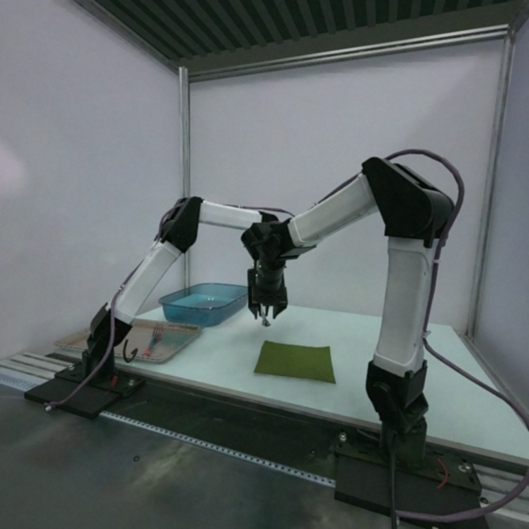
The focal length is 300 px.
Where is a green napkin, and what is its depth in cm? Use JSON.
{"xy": [287, 357], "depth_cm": 82.5}
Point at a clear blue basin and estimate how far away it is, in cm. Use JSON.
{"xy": [195, 308], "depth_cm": 99.3}
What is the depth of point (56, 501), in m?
0.394
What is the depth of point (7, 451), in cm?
47.5
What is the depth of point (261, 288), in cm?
69.6
